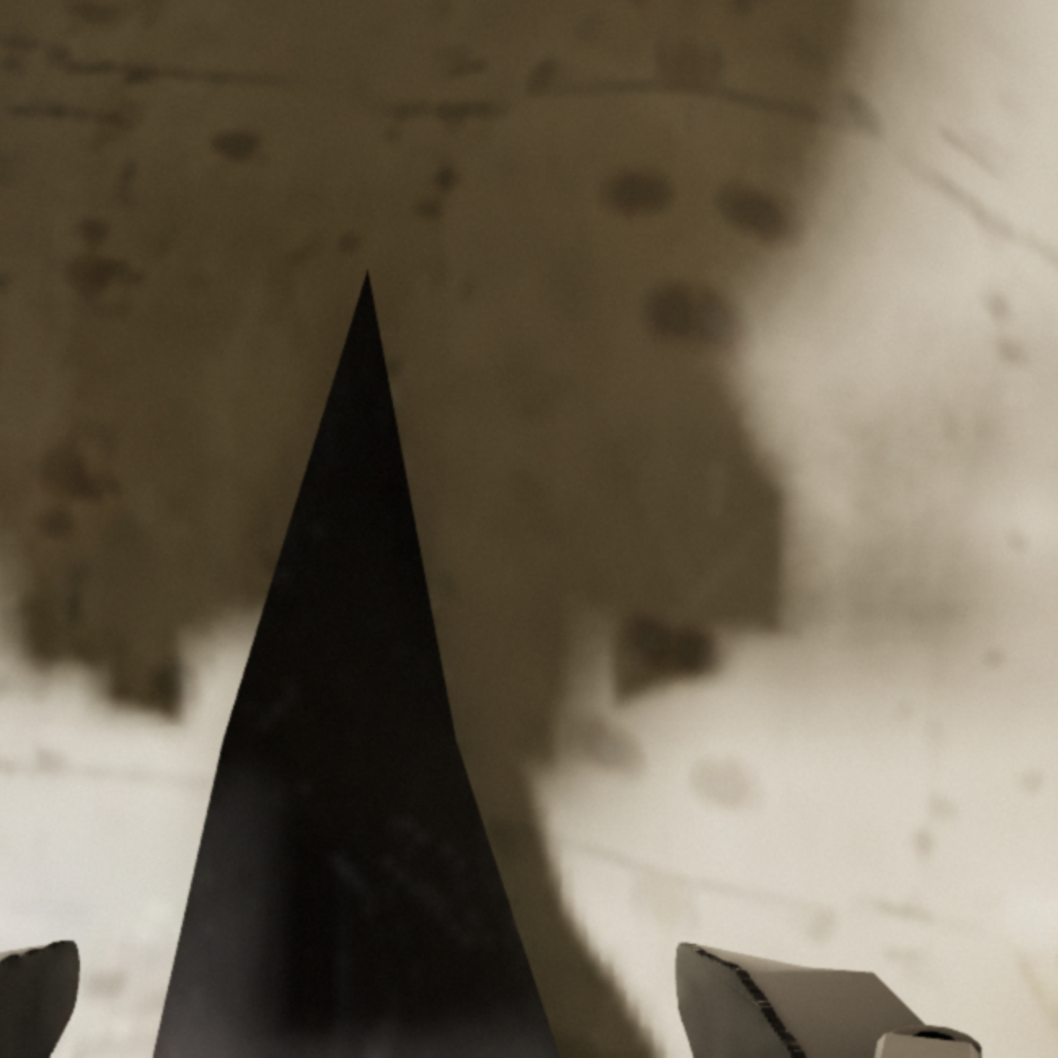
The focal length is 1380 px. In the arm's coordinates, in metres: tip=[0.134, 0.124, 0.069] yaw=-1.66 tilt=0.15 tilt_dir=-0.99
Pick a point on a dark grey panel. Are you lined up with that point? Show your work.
Dark grey panel: pixel (328, 812)
Where the gripper would land: (373, 950)
Error right in the image ≈ -0.005 m
Error up in the image ≈ 0.017 m
Image right, in the arm's axes = (cos(yaw), sin(yaw)) = (cos(-1.66), sin(-1.66)) = (-0.089, -0.996)
Image up, in the arm's axes = (-sin(yaw), cos(yaw)) = (0.996, -0.089)
Move = error right · image right + error up · image up = -0.005 · (-0.089, -0.996) + 0.017 · (0.996, -0.089) = (0.017, 0.003) m
Target = tip + move = (0.134, 0.124) + (0.017, 0.003) = (0.151, 0.127) m
Distance to move = √(0.017² + 0.003²) = 0.017 m
Lined up (within 0.02 m)? 0.017 < 0.02, so yes
